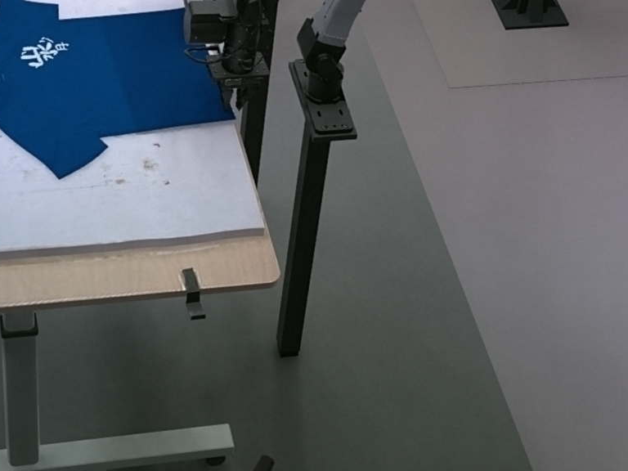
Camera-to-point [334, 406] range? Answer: Approximately 3.42 metres
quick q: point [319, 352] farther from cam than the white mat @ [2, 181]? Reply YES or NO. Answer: YES
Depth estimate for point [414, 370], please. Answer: Approximately 3.51 metres
